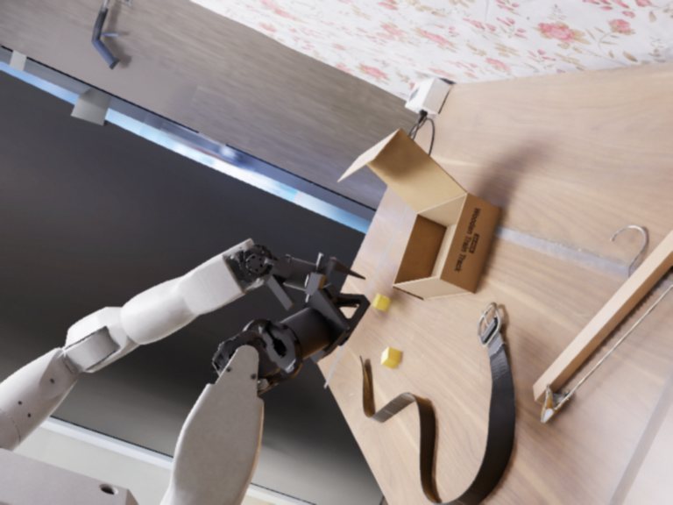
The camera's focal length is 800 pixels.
What's the range from the camera to the wooden hanger at <558, 369>? A rough figure will do.
Answer:
Roughly 93 centimetres.
distance from the wooden hanger at <558, 369> to the white power box at <434, 92>? A rough figure will do.
Answer:
Roughly 99 centimetres.
The white power box at <434, 92> is it farther from camera than the belt at <486, 478>?
Answer:
Yes.
Which of the cardboard box at <436, 267> or the spot at pixel <369, 128> is the shorter distance from the camera?
Answer:
The cardboard box at <436, 267>.
What depth would a depth sensor at the camera report for the spot at pixel <149, 29>? A rough figure will do.
Answer:
Roughly 293 centimetres.
What is the distance between the cardboard box at <436, 267> and the belt at <486, 478>, measured point to point? A rough figure will do.
Answer:
Roughly 53 centimetres.
What's the distance to the spot at pixel <265, 264> from the camera position? A rough figure will do.
Answer:
Roughly 156 centimetres.
